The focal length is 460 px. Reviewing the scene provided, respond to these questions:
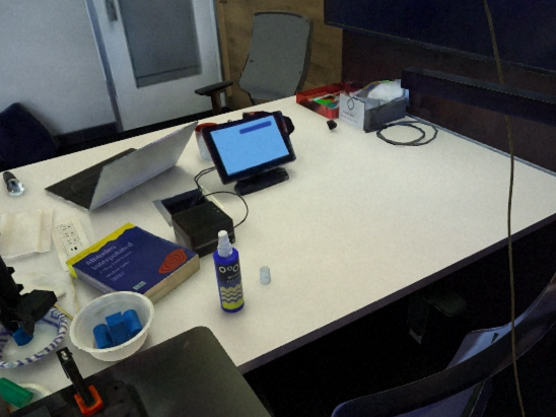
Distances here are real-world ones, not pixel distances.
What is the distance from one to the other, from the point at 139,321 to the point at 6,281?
0.807ft

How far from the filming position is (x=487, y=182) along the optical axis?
1.36 metres

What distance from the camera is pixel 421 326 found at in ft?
4.06

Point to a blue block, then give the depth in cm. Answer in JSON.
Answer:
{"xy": [115, 320], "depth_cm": 86.8}

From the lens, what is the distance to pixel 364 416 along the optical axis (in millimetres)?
565

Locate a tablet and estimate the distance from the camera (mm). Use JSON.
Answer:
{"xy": [250, 155], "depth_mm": 1360}

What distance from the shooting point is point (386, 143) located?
1.62 m

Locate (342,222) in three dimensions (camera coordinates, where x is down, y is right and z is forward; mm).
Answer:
(38, 170, 1219)

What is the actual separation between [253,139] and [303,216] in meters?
0.30

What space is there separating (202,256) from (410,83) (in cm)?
75.1

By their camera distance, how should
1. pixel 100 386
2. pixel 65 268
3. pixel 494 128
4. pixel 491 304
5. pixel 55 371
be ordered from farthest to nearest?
pixel 491 304
pixel 494 128
pixel 65 268
pixel 55 371
pixel 100 386

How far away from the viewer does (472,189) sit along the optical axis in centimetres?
133.2

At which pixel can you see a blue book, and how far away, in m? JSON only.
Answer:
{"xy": [144, 263], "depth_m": 1.040}

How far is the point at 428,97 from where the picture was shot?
171.1 centimetres

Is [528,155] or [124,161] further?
[528,155]

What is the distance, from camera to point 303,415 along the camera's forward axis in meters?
1.11

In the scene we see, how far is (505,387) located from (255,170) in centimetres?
117.9

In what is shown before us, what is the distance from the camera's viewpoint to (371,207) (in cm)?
127.5

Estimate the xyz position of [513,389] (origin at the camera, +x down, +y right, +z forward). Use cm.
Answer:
(63.6, 83.1, 162.1)

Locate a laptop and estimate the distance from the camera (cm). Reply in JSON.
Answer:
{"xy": [141, 167], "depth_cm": 133.9}

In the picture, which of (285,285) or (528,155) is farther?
(528,155)
